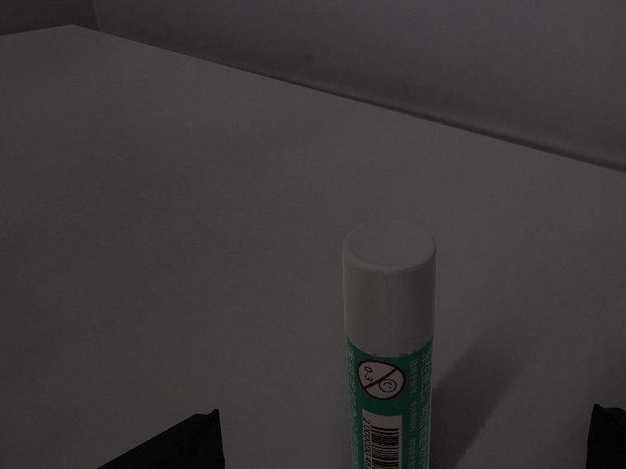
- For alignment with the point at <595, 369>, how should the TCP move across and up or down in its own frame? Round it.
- 7cm right; 4cm down
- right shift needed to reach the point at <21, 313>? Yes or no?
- no
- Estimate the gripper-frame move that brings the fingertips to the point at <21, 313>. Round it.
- 15cm left; 4cm down; 12cm forward
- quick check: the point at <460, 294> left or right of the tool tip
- right
